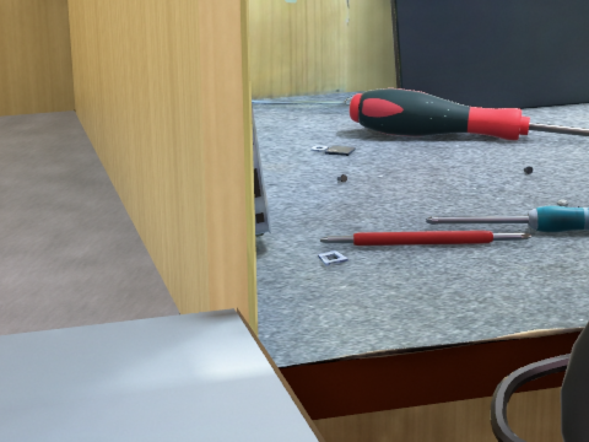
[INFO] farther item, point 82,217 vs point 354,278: point 82,217
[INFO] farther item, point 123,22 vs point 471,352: point 123,22
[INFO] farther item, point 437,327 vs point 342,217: point 342,217
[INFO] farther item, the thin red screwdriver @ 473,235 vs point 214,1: thin red screwdriver @ 473,235
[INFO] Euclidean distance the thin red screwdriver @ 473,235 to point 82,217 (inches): 8.1
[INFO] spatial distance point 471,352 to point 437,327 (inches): 0.8
